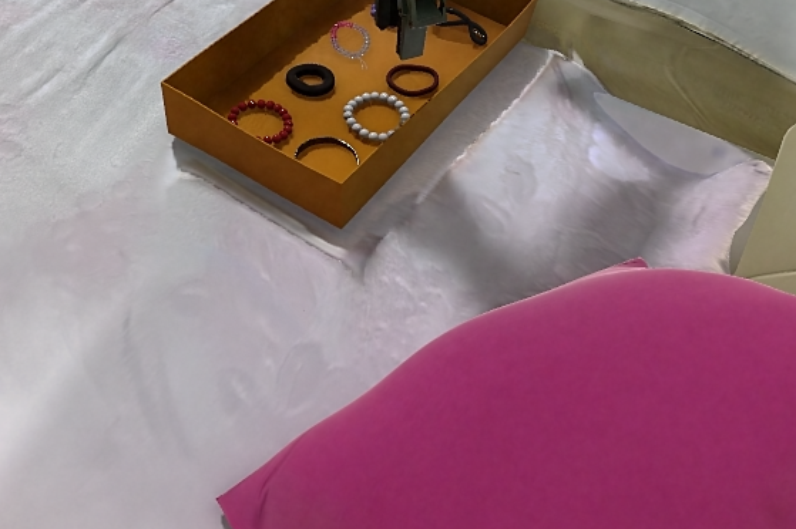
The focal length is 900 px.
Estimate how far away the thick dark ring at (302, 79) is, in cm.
90.0
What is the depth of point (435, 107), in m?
0.865
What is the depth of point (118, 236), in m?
0.813
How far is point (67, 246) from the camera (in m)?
0.801
